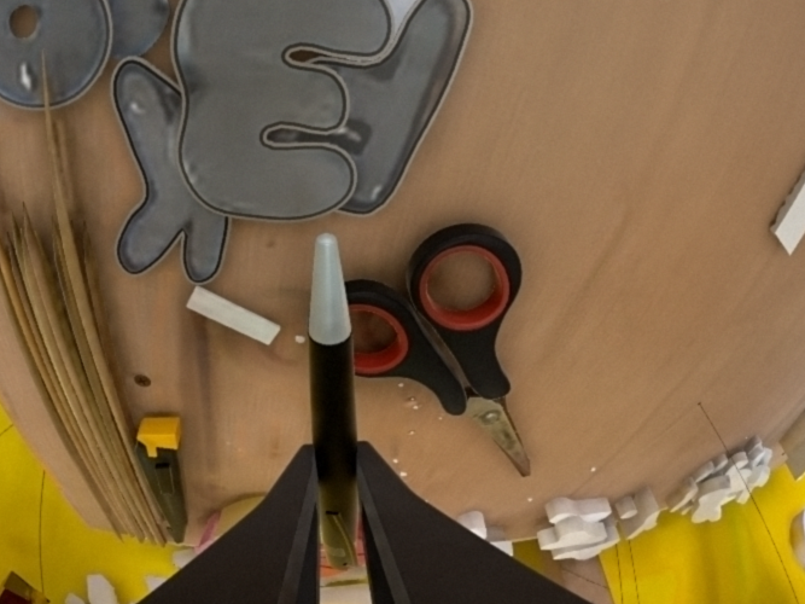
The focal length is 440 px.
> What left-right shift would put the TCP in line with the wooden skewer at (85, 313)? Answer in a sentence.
The side-to-side move that centers the gripper on the wooden skewer at (85, 313) is 3 inches to the left.
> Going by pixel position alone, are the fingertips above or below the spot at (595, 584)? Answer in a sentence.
The fingertips appear above the spot at (595, 584) in the image.
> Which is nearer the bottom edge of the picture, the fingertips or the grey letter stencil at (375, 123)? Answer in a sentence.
The fingertips are nearer the bottom of the picture than the grey letter stencil at (375, 123).
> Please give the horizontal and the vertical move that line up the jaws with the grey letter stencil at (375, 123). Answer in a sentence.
In the wrist camera view, aligning the jaws with the grey letter stencil at (375, 123) takes a move of 0 inches to the right and 3 inches up.
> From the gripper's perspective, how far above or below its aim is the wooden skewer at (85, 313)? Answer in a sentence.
To line the gripper up with the wooden skewer at (85, 313) in its own frame, it must move 1 inch up.
